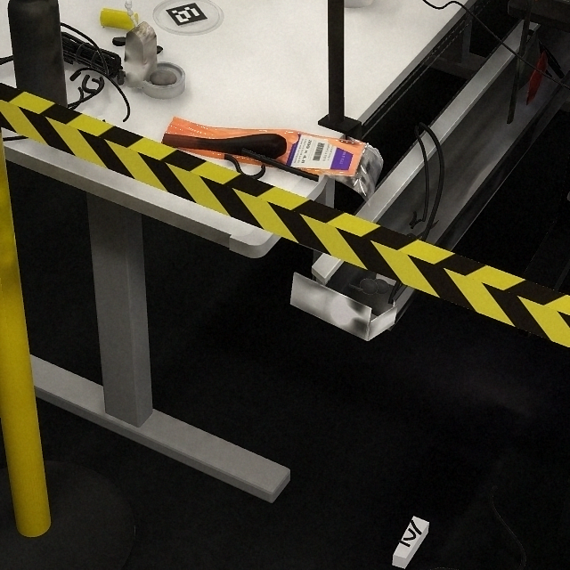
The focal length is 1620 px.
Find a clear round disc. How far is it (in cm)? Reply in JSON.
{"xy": [179, 23], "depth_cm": 277.8}
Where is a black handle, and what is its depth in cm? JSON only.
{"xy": [273, 142], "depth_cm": 246.9}
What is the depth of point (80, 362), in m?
3.266
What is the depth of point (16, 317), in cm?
253.1
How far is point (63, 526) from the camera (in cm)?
289.7
